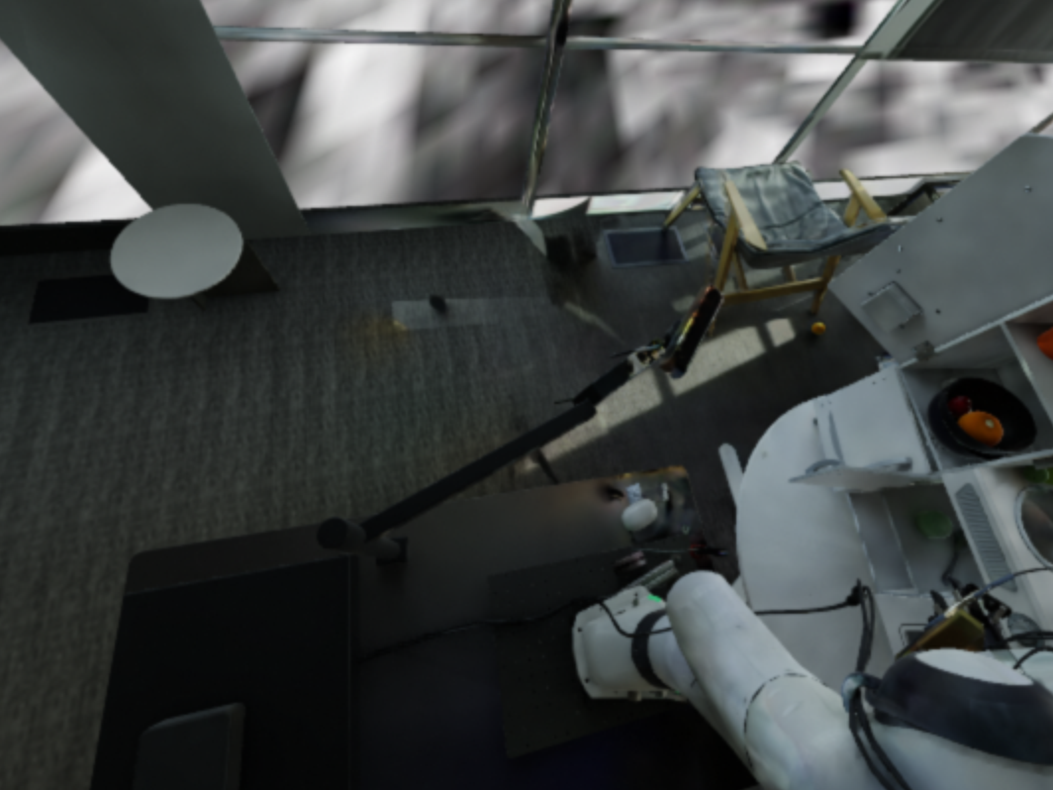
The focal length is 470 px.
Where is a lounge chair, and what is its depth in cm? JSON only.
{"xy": [788, 228], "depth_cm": 224.7}
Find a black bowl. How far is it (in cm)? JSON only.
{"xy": [939, 430], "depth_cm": 101.1}
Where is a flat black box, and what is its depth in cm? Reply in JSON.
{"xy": [200, 757], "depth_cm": 68.2}
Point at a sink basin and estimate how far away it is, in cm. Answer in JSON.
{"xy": [1050, 543], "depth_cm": 94.9}
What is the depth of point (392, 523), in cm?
62.0
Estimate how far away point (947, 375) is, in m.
1.137
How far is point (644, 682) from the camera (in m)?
0.809
